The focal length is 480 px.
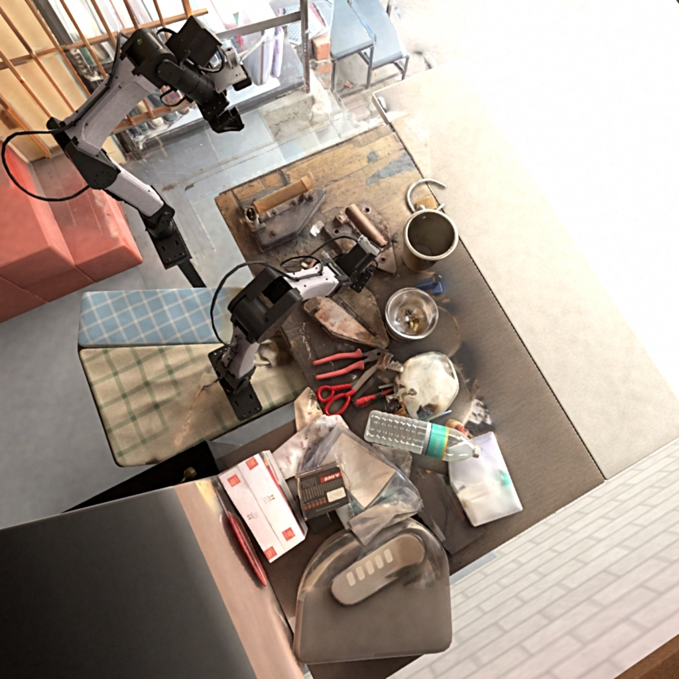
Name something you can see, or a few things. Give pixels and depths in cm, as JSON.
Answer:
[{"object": "clear plastic water bottle", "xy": [453, 441], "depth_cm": 115.7}, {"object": "white plastic bag", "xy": [439, 384], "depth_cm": 120.7}, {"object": "round metal container", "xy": [410, 311], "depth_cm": 130.9}, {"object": "white cardboard box", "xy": [263, 487], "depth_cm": 109.1}]

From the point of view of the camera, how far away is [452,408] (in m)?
1.293

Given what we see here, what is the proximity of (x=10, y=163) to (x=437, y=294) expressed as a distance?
5.500 feet

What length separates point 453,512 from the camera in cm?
121.0

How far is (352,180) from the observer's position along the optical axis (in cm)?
143.1

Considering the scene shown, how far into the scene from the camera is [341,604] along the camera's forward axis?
3.528 feet

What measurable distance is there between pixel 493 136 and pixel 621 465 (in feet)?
3.371

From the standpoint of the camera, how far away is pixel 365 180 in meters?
1.434

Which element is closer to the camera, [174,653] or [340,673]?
[174,653]

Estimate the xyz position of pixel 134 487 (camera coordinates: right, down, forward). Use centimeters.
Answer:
(-52.2, 37.8, 122.7)

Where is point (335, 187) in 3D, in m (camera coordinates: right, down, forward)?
(-0.013, -0.448, 1.422)

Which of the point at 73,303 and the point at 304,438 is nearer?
the point at 304,438

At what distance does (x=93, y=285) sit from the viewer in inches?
83.87

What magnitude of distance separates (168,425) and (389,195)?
0.907 m

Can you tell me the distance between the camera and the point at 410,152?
146.6 centimetres

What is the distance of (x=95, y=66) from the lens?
1774mm

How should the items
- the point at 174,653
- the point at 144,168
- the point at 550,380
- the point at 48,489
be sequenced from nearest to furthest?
the point at 174,653 → the point at 550,380 → the point at 48,489 → the point at 144,168

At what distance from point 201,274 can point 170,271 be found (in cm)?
14.2
